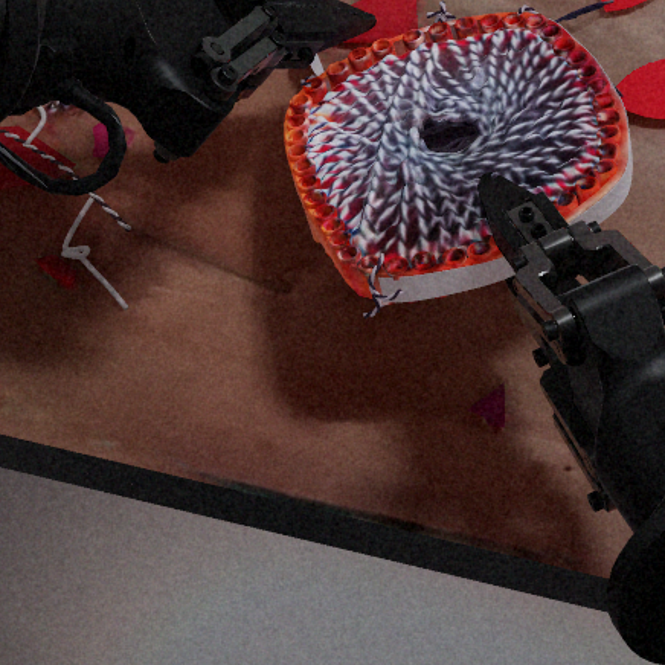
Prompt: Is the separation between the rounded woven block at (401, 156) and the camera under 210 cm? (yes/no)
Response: Yes

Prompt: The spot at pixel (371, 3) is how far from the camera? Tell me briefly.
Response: 109.6 cm, roughly.

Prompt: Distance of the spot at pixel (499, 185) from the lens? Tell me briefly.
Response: The camera is 99.4 cm from the spot at pixel (499, 185).

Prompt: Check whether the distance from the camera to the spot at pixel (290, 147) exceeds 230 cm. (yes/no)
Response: No

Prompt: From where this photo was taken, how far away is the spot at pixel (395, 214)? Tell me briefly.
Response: Approximately 100.5 cm.

